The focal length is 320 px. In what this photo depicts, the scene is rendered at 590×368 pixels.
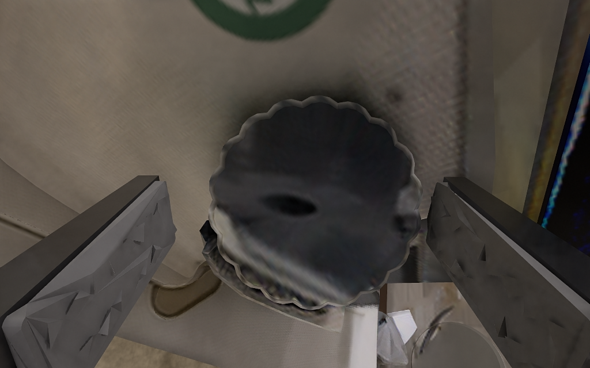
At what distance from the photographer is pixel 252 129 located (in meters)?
0.06

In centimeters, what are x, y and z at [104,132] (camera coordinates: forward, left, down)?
(10.0, 6.0, -1.6)

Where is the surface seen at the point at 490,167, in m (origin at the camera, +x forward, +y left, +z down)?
(0.079, -0.049, -0.004)

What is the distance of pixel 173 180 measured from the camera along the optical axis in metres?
0.11

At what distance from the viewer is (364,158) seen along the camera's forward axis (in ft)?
0.20

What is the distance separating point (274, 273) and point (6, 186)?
10.9cm

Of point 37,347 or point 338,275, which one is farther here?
point 338,275

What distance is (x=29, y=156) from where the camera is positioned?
0.379ft

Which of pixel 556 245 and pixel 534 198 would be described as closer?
pixel 556 245

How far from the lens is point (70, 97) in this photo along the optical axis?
3.64 inches

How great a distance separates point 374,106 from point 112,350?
0.430 ft

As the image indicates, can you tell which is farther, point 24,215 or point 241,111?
point 24,215

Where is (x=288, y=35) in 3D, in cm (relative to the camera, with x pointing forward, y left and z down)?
(6.4, 0.1, -3.0)

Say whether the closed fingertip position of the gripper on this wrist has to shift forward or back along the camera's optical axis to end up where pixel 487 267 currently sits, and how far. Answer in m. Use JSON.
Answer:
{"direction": "back", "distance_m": 0.022}

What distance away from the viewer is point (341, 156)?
0.205ft

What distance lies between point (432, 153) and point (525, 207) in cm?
2.3

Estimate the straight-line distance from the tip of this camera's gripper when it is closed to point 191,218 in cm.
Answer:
7.4

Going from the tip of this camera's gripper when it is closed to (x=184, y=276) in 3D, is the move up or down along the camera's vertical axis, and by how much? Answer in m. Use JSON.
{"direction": "down", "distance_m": 0.039}

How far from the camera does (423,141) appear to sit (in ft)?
0.25

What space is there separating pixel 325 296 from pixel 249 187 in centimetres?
2.7

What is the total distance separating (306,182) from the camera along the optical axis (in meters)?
0.06

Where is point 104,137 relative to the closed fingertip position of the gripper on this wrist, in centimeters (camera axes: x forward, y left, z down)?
(3.2, 6.2, -2.1)

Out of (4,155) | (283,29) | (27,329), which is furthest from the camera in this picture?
(4,155)

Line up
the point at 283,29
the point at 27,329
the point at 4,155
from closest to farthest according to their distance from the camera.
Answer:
the point at 27,329 < the point at 283,29 < the point at 4,155

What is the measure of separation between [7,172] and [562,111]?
15.7 centimetres

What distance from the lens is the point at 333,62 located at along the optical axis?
66mm
